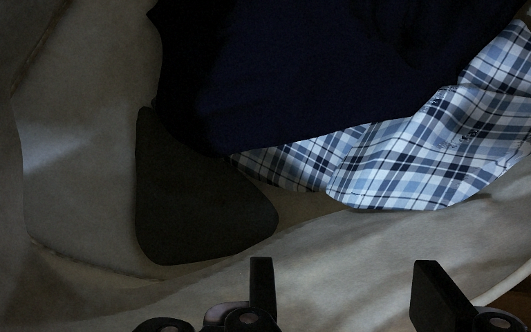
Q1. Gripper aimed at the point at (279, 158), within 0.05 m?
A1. yes

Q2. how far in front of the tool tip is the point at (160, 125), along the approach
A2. Along the gripper's pointing direction, the point at (160, 125) lies ahead of the fingertips by 0.320 m.

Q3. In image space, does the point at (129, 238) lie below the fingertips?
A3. No.

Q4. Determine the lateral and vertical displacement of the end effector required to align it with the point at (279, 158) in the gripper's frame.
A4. The in-plane displacement from the gripper axis to the point at (279, 158) amounts to 0.006 m to the left and 0.027 m down.

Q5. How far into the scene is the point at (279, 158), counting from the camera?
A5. The range from the camera to the point at (279, 158) is 0.492 m.

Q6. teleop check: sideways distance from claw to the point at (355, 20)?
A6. Taken left-right from the claw, the point at (355, 20) is located 0.039 m to the right.

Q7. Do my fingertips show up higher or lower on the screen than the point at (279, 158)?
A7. The fingertips are lower in the photo.

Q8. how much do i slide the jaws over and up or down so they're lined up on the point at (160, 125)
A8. The gripper is lined up with the point at (160, 125) once it moves 0.121 m to the left and 0.007 m up.

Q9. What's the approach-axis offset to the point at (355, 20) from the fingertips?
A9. Only counting the approach direction, the point at (355, 20) is forward of the fingertip plane by 0.198 m.

